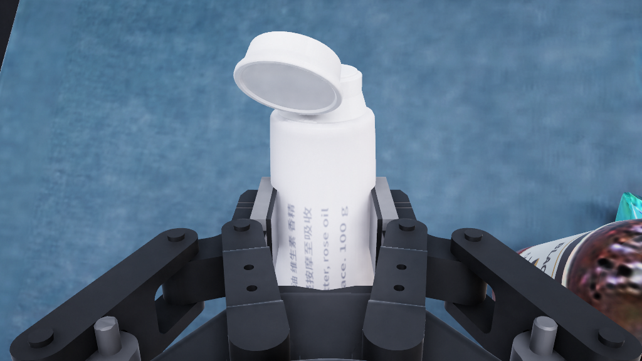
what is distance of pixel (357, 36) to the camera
0.402m.
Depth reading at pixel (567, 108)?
0.383m.
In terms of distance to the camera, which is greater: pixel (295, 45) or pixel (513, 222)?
Pixel (513, 222).
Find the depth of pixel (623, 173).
0.372m.
